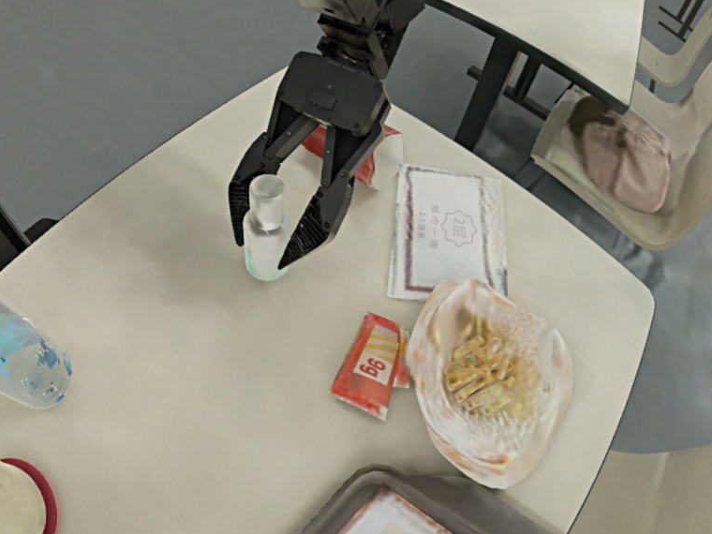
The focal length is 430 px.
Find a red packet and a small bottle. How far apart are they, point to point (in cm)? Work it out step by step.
Red packet: pixel (368, 382), depth ≈ 34.2 cm
Small bottle: pixel (261, 237), depth ≈ 33.4 cm
Offset across the image ≈ 14.7 cm
Depth offset = 34.2 − 33.4 = 0.8 cm
Distance = √(offset across the image² + depth offset²) = √(14.7² + 0.8²) = 14.7 cm
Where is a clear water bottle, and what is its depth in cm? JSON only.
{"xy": [2, 355], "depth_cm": 23.2}
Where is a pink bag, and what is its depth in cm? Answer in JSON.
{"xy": [610, 138], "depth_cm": 86.4}
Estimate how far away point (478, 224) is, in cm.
44.6
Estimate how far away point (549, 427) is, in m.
0.318
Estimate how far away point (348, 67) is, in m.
0.312
